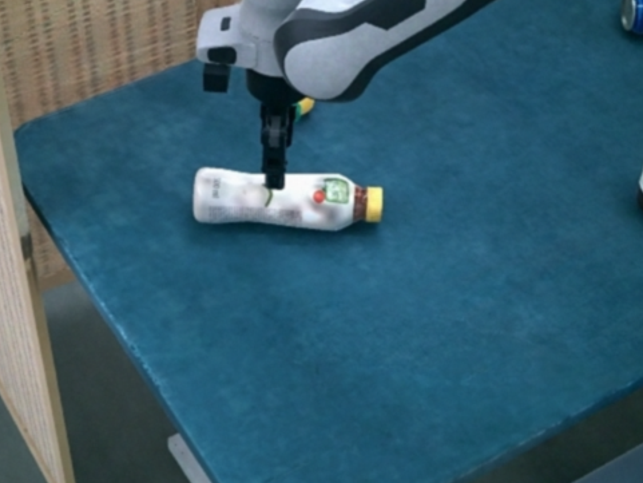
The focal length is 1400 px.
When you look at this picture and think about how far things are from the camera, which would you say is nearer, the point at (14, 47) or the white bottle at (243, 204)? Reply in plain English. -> In the depth comparison of the point at (14, 47) and the white bottle at (243, 204), the closer one is the white bottle at (243, 204).
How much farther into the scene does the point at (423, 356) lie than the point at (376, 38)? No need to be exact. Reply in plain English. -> Depth-wise, the point at (423, 356) exceeds the point at (376, 38) by 1 ft.
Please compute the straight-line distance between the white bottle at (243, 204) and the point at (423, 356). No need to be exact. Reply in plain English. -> The estimated distance from the point at (423, 356) to the white bottle at (243, 204) is 1 ft.
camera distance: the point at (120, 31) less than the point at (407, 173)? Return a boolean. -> False
